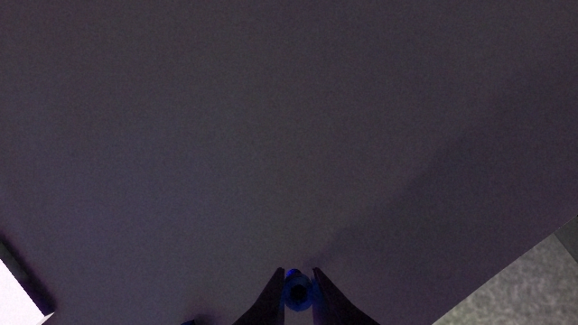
camera range to point <416, 36> (m) = 0.156
estimated depth of the small blue cylinder at <296, 299> (m) = 0.100
point <551, 250> depth (m) = 0.877
viewer distance to point <96, 84> (m) = 0.151
distance from the small blue cylinder at <296, 299> to point <6, 106> (m) = 0.194
camera range to point <79, 72> (m) = 0.152
depth to point <6, 106> (m) = 0.148
distance camera to point <114, 174> (m) = 0.142
